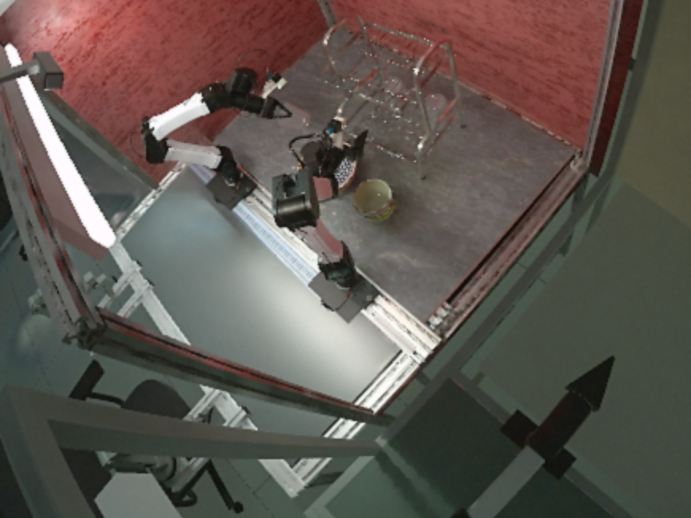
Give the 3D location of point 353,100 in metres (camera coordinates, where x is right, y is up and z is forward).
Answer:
(0.023, 0.567, 1.634)

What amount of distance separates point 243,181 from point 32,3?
37.14 inches

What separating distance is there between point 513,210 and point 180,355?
1.08 metres

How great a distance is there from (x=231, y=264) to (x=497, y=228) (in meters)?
0.84

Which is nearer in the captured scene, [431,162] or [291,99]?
[431,162]

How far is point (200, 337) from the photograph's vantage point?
1447 mm

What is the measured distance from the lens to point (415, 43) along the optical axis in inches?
61.74

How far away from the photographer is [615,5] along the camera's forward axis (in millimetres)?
782

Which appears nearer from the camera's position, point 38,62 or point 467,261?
point 38,62

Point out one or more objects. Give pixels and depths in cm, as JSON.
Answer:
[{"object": "silver dish rack", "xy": [432, 48], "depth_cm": 108.0}, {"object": "pale green bowl", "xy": [372, 196], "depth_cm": 138.6}]

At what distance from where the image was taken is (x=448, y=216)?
4.414 ft

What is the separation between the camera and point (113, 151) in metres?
1.55

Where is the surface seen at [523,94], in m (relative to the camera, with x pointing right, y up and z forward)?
(0.546, 0.516, 1.337)

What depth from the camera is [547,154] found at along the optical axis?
1322 millimetres

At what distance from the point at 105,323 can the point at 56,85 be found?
0.56m

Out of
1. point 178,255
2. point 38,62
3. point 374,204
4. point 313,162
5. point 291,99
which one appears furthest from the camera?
point 291,99

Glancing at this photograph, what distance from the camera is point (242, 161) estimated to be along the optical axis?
1.68 metres

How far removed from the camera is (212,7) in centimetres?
146.4
